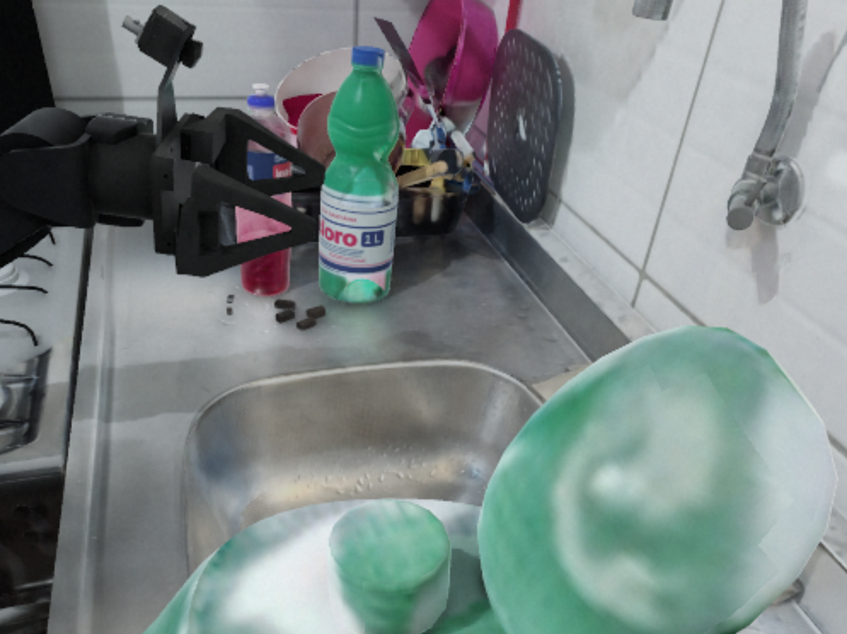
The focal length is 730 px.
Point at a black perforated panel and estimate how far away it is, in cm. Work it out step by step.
Pixel: (520, 121)
Opposite edges: (514, 214), (532, 37)
Apparent span = √((532 − 514)² + (214 − 37)²) = 178 px
Physical span ≈ 21.4 cm
Depth = focal length × physical span / apparent span = 730 × 21.4 / 178 = 87.8 cm
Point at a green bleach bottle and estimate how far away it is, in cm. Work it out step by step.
Pixel: (358, 147)
Opposite edges: (349, 303), (371, 69)
Apparent span = √((371 − 349)² + (303 − 69)²) = 235 px
Physical span ≈ 25.6 cm
Depth = focal length × physical span / apparent span = 730 × 25.6 / 235 = 79.5 cm
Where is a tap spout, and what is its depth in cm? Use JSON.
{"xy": [788, 62], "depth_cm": 50.3}
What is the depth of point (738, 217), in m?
0.52
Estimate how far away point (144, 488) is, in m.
0.61
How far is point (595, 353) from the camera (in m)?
0.81
